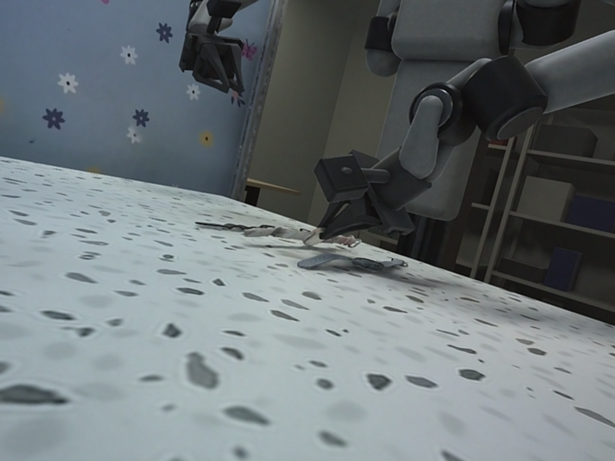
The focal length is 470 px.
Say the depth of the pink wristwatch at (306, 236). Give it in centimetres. 57.2 cm
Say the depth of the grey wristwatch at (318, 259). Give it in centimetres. 46.1 cm
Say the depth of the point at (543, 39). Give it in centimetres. 76.6 cm
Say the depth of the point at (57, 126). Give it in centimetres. 89.2 cm
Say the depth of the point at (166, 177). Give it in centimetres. 108.3 cm
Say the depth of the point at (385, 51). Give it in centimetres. 95.5 cm
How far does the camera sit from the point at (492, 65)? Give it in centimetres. 44.3 cm
